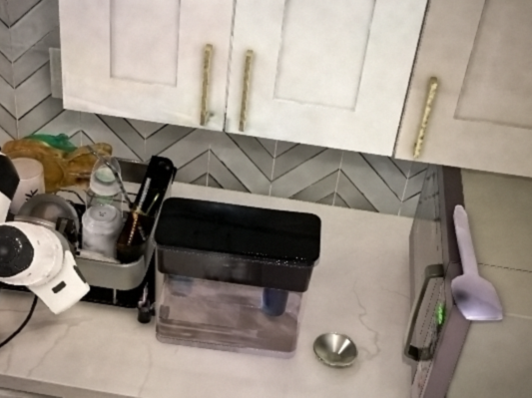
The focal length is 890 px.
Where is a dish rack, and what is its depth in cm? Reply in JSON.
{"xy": [122, 274], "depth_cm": 165.3}
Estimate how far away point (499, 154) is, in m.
1.526
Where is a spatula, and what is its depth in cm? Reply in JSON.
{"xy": [477, 301], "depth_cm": 132.5}
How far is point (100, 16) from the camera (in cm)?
147.6
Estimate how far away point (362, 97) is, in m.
1.498
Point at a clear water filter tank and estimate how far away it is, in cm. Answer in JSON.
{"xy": [257, 321], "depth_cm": 160.4}
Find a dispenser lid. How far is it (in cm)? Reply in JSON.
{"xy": [300, 242], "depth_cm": 152.7}
